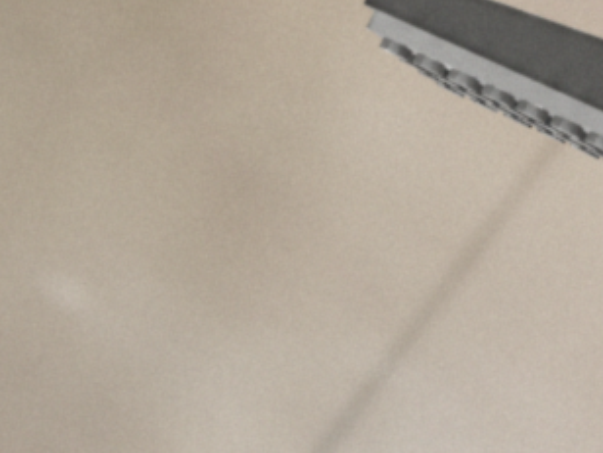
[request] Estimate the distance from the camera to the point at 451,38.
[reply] The z-distance from the camera to the point at 451,38 is 21.4 inches.
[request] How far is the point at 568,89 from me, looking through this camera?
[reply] Along the camera's viewing axis, the point at 568,89 is 21.1 inches out.
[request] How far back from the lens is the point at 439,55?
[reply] From where the picture was taken, the point at 439,55 is about 21.4 inches away.
